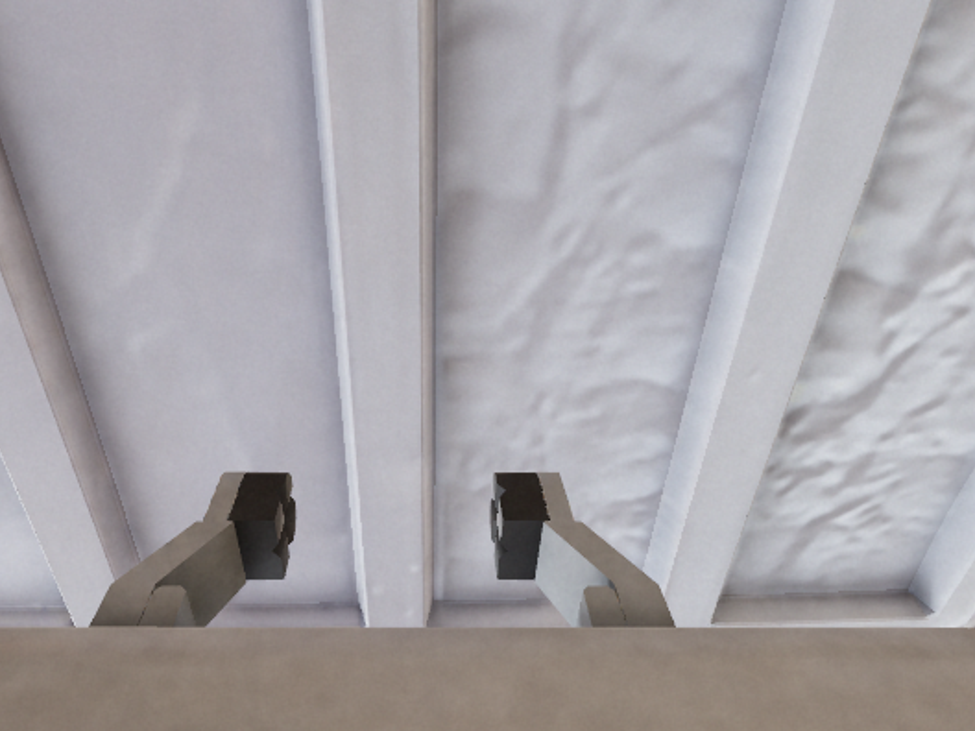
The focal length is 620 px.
In the direction the gripper is pointing, how far off is the point at (584,408)?
=> 3.5 in
The point at (23,301) is on the left or the right of the end effector?
=> left
Report the distance the point at (23,301) lies ahead of the fingertips along the gripper's heading.
=> 3.1 in
Tell me the sideways distance I'd have to cover to line up with the point at (584,408).
=> 2.8 in to the right
